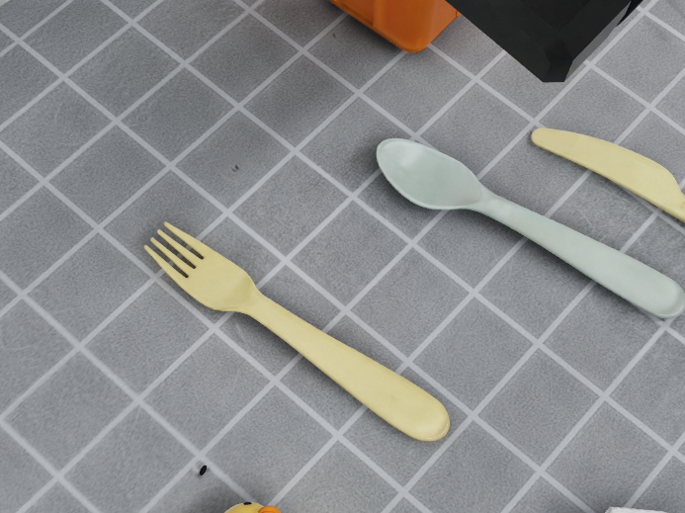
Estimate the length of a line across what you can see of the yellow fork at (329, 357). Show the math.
Actual span ≈ 16.4 cm
Edge pixels: (150, 238), (444, 434)
Span in pixels = sqrt((444 - 150)^2 + (434 - 238)^2) = 353 px
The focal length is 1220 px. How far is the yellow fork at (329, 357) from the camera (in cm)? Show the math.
Depth = focal length * actual span / span in pixels = 1220 * 16.4 / 353 = 56.7 cm
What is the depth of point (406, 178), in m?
0.592
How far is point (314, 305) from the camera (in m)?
0.567
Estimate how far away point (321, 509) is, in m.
0.525
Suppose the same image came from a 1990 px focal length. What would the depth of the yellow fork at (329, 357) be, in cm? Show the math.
Depth = focal length * actual span / span in pixels = 1990 * 16.4 / 353 = 92.5 cm
